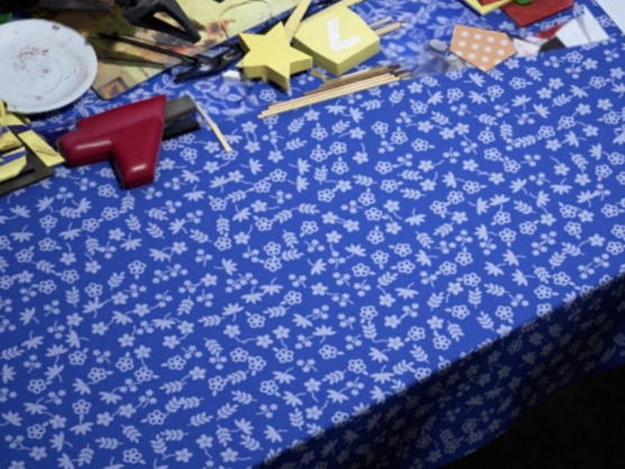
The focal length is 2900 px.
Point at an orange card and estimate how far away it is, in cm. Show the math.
Location: (470, 48)
Edges: (451, 44), (512, 56)
Size in the image = √((512 − 451)² + (56 − 44)²) = 62 px
Actual size ≈ 7.3 cm
Depth = focal length × actual size / size in the image = 2900 × 7.3 / 62 = 341.5 cm
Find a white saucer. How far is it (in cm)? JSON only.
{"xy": [65, 70], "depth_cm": 335.3}
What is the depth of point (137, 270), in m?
3.159
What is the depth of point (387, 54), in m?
3.395
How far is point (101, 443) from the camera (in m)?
2.998
